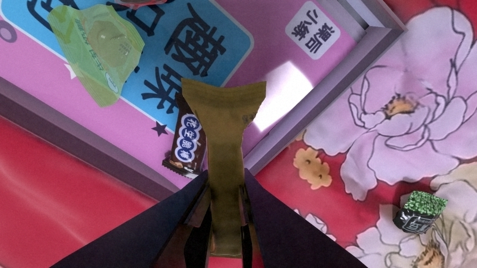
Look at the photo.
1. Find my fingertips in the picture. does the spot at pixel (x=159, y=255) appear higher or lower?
lower
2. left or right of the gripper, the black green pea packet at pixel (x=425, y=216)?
right
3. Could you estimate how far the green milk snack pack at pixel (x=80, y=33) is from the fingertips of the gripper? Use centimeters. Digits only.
15.7
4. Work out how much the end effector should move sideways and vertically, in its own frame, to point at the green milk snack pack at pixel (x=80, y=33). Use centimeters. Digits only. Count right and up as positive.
(-11.3, 7.9)
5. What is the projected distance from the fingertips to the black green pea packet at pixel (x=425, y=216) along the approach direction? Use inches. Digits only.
1.9
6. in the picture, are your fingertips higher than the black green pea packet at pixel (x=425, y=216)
yes
